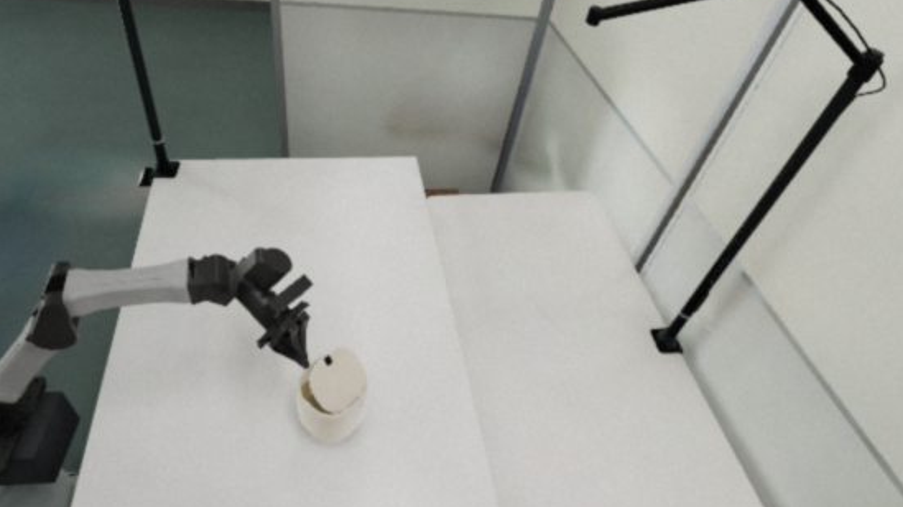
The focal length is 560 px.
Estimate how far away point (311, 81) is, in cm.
219.0
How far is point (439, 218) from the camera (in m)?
1.738
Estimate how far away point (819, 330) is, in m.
1.154
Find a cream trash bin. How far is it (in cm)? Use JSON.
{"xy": [331, 384], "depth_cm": 109.5}
